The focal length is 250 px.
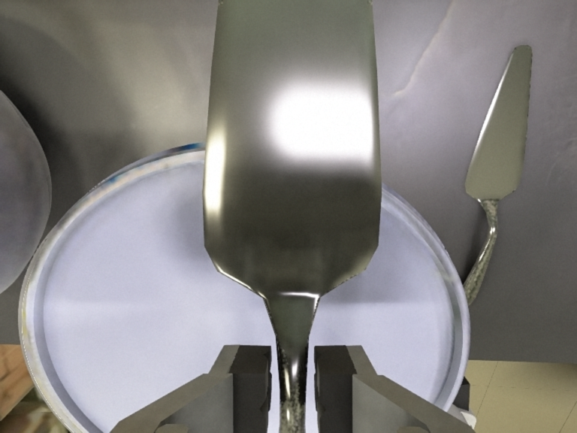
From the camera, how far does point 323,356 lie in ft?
0.232

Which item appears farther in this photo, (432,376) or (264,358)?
(432,376)

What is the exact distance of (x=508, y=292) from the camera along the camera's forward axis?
27.9cm

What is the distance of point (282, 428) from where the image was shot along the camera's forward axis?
7.2 cm

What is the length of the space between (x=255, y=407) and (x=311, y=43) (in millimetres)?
90

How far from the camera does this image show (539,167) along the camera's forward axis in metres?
0.237

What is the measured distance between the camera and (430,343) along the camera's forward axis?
150mm

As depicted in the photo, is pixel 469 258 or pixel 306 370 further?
pixel 469 258

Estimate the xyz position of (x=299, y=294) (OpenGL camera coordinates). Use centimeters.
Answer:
(0.3, -2.4, -7.8)

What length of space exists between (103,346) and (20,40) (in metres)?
0.258

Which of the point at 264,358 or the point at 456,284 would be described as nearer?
the point at 264,358

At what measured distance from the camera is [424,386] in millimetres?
160

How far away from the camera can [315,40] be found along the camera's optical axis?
0.198ft

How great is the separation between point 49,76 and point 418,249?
32.0 cm

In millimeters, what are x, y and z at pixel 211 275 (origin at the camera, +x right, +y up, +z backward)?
(-42, -32, -137)

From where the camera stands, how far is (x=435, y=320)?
144mm

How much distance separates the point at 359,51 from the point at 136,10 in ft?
0.770
